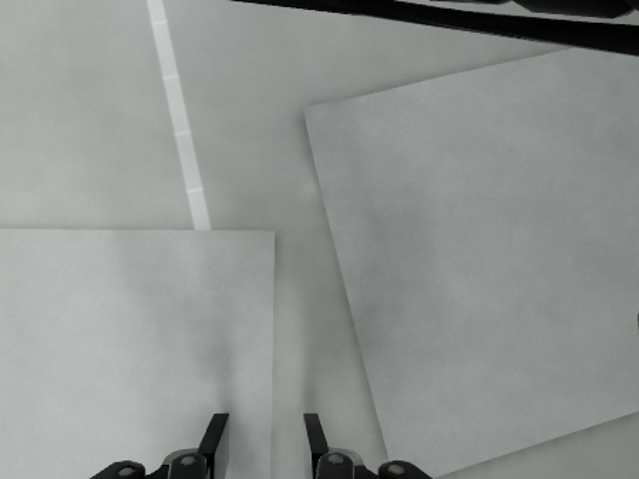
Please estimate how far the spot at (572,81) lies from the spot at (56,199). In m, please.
approx 0.288 m

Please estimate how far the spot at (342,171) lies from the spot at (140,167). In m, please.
approx 0.109 m

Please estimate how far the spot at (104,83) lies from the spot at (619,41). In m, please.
approx 0.209 m

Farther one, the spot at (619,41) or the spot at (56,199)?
The spot at (56,199) sits farther back.

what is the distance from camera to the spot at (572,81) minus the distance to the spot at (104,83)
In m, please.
Estimated 0.033 m.

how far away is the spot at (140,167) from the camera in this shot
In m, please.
Maybe 0.175 m.

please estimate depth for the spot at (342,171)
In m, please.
I'd estimate 0.187 m.

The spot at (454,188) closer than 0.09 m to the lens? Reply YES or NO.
NO

